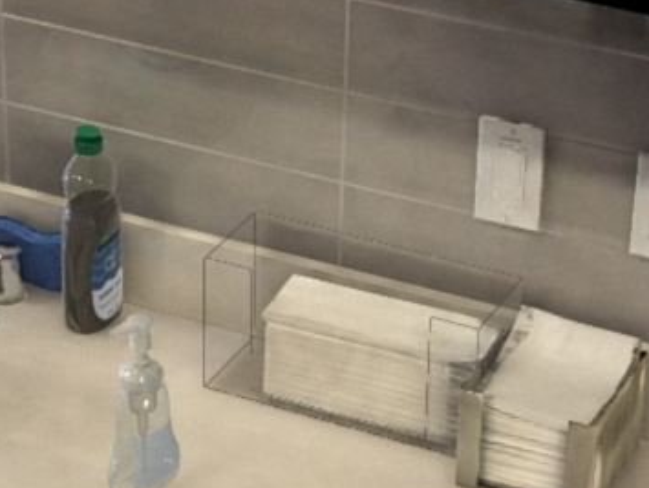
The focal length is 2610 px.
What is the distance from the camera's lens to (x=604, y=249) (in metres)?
2.587

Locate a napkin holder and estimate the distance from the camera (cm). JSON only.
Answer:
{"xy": [587, 450], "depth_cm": 247.6}

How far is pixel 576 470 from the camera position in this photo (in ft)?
8.175

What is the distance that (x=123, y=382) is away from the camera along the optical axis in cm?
249.3

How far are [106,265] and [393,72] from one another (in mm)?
401

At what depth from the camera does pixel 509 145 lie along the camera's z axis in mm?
2573

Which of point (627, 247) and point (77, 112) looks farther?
point (77, 112)

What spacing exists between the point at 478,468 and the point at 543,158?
0.312 m

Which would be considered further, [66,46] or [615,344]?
[66,46]

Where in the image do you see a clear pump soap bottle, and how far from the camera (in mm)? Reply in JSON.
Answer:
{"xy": [152, 454], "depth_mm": 2523}

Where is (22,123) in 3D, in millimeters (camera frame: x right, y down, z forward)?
(-327, -131, 2838)

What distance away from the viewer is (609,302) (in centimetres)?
261.1

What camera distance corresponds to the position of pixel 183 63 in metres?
2.711

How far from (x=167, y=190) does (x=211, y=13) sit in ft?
0.731

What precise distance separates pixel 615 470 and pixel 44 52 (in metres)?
0.756

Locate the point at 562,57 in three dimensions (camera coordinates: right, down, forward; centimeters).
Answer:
(22.9, -18.0, 251.5)

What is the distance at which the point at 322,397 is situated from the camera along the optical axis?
2.669 meters

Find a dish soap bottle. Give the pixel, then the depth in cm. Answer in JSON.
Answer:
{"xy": [103, 291], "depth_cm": 279.1}

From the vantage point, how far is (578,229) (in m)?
2.590
